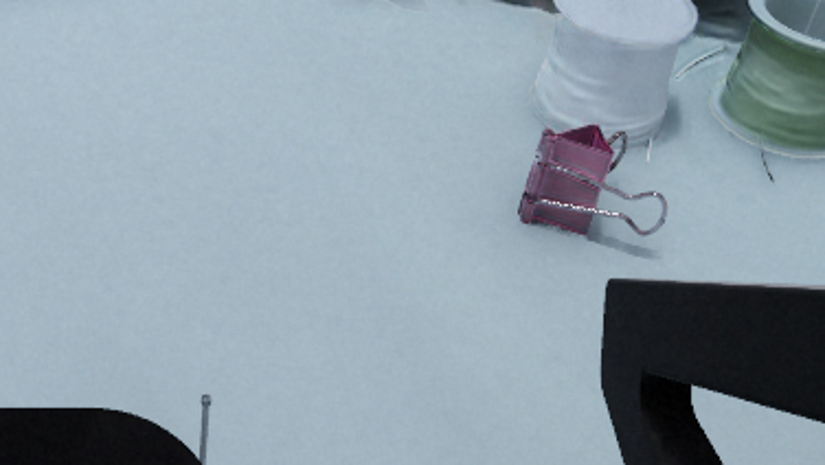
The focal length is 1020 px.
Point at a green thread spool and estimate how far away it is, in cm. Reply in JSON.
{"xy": [799, 95], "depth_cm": 35.1}
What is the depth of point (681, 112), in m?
0.38
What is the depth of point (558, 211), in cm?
31.8
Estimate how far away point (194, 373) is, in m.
0.26
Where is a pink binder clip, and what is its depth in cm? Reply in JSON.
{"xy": [567, 174], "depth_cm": 31.0}
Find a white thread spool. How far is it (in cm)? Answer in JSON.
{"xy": [613, 18], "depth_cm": 34.0}
